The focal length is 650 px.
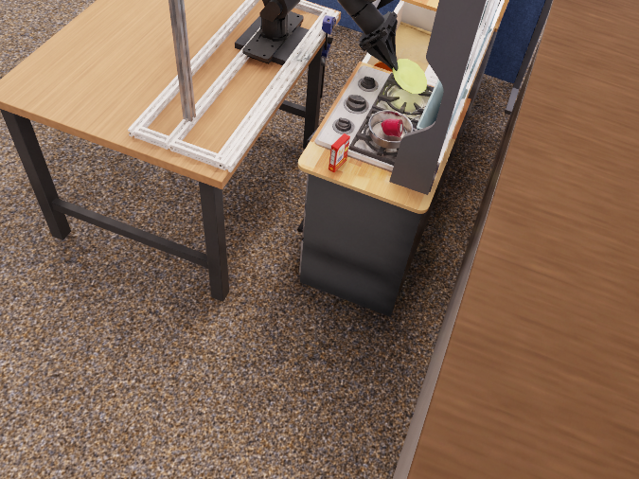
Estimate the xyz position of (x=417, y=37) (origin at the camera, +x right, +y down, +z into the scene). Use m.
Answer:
(0.284, -0.584, 1.803)

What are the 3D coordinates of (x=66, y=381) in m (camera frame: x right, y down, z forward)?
(-0.580, 0.321, 1.650)

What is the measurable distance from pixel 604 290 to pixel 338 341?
0.815 m

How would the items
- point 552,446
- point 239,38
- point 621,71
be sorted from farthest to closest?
point 239,38 > point 621,71 > point 552,446

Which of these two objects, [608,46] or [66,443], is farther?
[66,443]

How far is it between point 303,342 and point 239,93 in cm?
65.9

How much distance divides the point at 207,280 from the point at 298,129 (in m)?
0.627

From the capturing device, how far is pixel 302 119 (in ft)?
7.178

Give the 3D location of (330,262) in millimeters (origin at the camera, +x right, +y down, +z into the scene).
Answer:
(34, 56, 1694)

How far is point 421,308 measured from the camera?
71.02 inches

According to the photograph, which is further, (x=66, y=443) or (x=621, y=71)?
(x=66, y=443)

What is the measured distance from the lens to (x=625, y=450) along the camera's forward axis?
91.6 cm

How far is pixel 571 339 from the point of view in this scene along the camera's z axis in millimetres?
1009

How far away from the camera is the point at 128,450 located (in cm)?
156.8

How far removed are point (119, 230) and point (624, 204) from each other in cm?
120.0

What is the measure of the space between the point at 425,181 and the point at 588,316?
43.4 centimetres

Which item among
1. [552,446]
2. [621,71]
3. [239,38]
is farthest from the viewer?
[239,38]

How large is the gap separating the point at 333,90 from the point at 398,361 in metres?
1.029

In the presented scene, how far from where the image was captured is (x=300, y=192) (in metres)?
2.009

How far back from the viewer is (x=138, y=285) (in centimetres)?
180.1

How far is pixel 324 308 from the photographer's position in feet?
5.871

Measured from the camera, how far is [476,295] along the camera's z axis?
104.5cm
